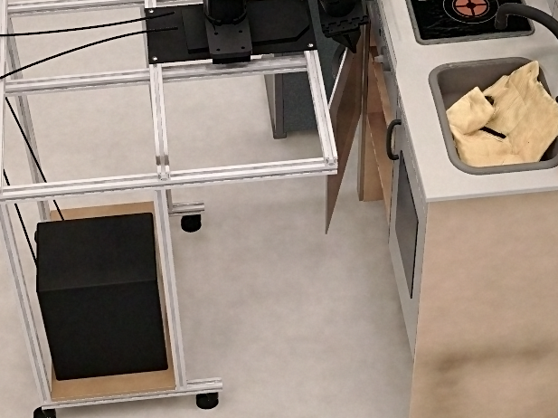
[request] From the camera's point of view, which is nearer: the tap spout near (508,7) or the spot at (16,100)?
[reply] tap spout near (508,7)
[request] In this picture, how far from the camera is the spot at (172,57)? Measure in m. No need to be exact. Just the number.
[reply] 2.4
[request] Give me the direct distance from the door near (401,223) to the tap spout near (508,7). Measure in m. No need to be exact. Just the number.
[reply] 0.4
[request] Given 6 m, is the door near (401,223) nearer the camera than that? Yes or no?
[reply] Yes.
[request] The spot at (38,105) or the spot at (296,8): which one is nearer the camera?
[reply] spot at (296,8)
